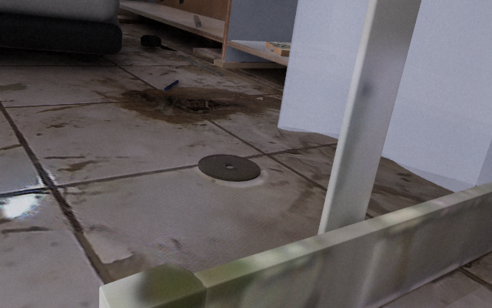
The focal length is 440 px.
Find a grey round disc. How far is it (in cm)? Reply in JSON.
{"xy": [214, 165], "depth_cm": 58.2}
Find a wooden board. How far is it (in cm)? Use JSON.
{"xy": [275, 48], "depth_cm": 110.8}
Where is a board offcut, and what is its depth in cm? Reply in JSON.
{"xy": [212, 52], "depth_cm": 136.1}
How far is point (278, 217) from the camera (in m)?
0.479
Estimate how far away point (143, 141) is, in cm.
63.8
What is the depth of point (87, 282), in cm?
34.2
